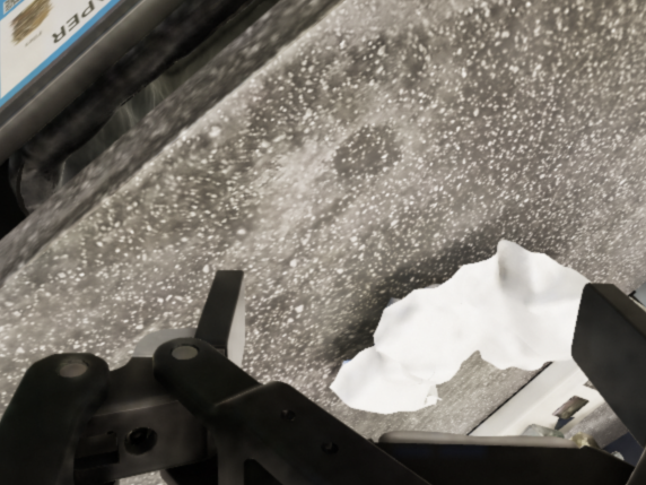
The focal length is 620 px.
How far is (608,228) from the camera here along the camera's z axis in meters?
0.422

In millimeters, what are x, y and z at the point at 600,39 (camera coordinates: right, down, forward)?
(135, -100, 311)

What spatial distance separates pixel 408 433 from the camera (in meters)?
0.100

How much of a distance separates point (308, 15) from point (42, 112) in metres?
0.242

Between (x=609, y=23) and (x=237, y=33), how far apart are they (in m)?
0.835

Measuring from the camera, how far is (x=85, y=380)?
103mm

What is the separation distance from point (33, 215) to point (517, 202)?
264mm

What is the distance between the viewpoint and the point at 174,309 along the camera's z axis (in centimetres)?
32.1

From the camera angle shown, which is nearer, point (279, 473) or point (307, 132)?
point (279, 473)

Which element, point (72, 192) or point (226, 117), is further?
point (72, 192)

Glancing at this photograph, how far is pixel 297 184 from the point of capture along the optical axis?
29.8 cm

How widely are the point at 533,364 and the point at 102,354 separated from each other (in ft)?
0.798

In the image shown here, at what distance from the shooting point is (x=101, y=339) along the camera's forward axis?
0.315 m

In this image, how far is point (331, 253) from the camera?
1.109 ft

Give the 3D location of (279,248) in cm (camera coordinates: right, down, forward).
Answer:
(-2.3, 0.3, 32.1)

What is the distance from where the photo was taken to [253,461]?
0.305 ft

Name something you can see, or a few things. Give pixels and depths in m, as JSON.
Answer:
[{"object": "white tissue", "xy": [429, 322], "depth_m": 0.345}]
